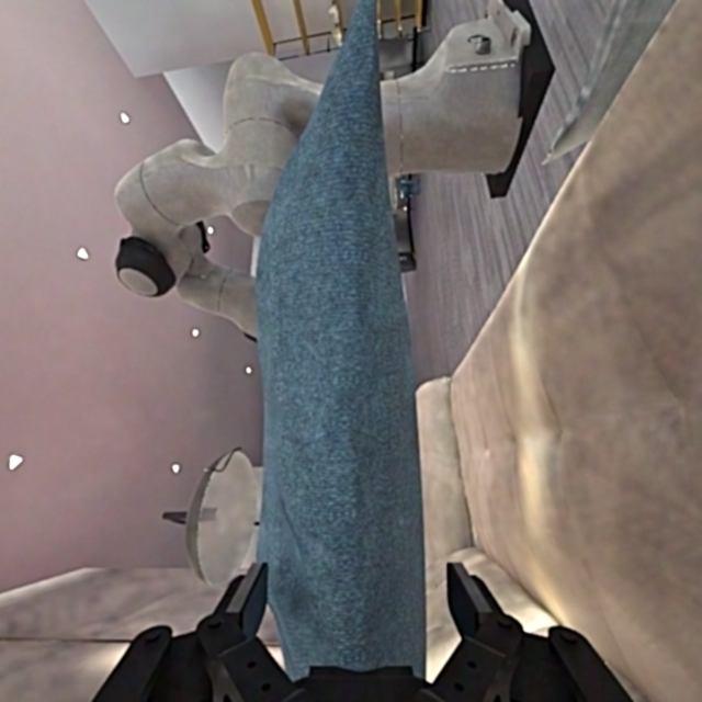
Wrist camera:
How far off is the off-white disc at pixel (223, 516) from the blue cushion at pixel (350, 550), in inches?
49.6
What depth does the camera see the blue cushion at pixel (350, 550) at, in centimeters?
13.6
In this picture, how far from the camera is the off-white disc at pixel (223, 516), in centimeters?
119.3
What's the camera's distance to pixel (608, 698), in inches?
3.5
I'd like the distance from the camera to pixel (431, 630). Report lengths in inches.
27.9
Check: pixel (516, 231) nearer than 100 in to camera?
Yes
